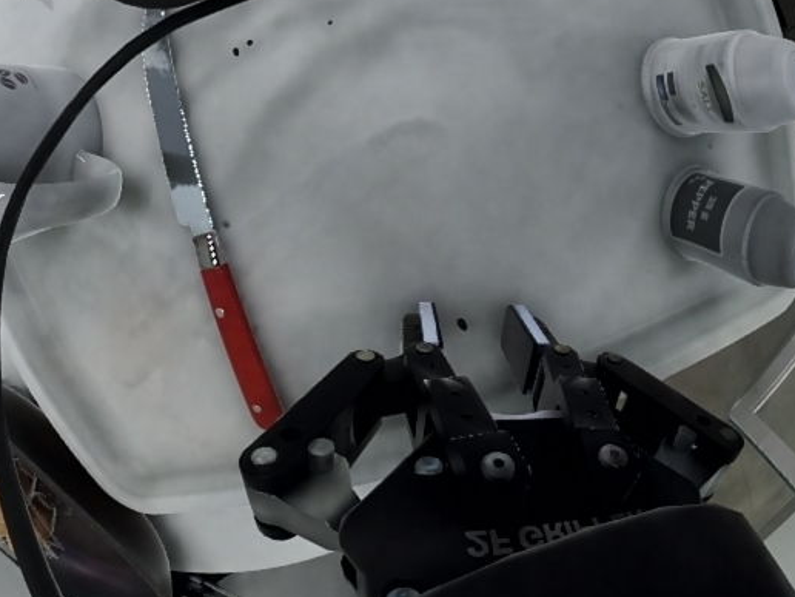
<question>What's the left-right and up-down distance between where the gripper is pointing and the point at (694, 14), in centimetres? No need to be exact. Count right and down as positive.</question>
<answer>[11, -15]</answer>
